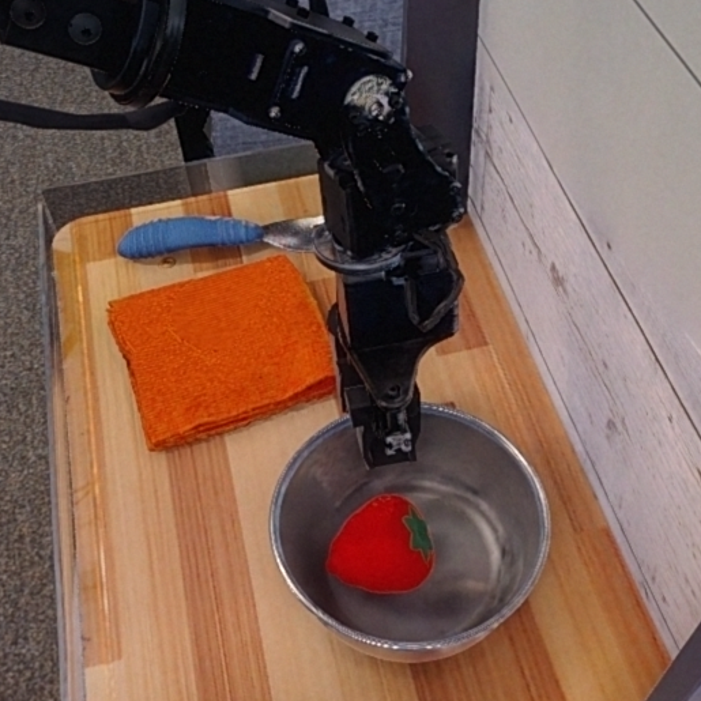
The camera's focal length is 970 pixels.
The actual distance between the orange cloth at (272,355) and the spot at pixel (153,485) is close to 0.091 m.
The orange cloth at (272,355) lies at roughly 0.510 m from the camera.
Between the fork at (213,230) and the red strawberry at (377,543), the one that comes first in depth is the red strawberry.
